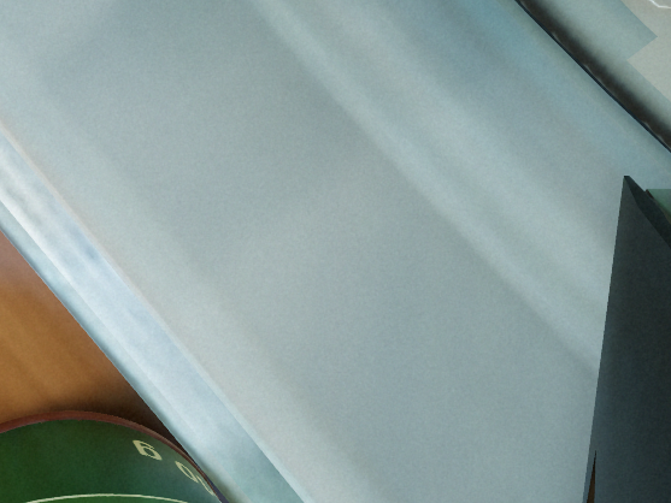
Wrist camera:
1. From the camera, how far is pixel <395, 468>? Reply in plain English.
About 13.3 centimetres from the camera.
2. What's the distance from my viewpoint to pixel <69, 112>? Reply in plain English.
Estimated at 13.8 centimetres.
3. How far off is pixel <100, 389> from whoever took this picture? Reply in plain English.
Maybe 25.1 centimetres.
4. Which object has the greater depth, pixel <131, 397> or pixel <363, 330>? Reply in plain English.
That would be pixel <131, 397>.
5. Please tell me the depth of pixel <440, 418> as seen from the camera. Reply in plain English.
The depth is 13.3 centimetres.
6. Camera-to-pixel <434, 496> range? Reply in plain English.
It's roughly 13.2 centimetres from the lens.
